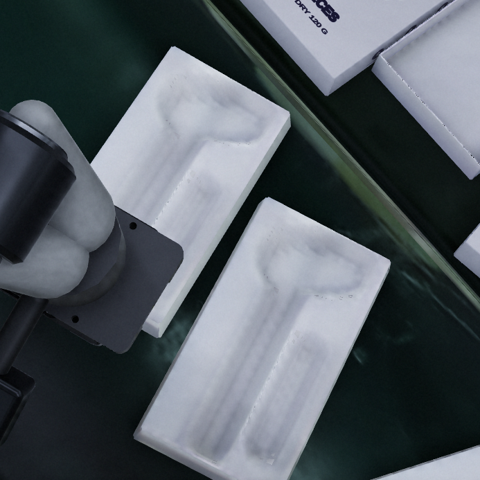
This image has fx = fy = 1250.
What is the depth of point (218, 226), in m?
0.815
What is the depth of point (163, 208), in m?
0.815
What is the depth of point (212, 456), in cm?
77.7
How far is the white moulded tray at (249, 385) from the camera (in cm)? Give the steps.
Real span ≈ 18.3 cm
Edge pixels: (202, 474), (330, 228)
Span in pixels = sqrt((330 - 202)^2 + (474 - 228)^2) = 277 px
Distance from the camera = focal length * real span / span in pixels = 1250 * 18.3 / 277 = 82.6 cm
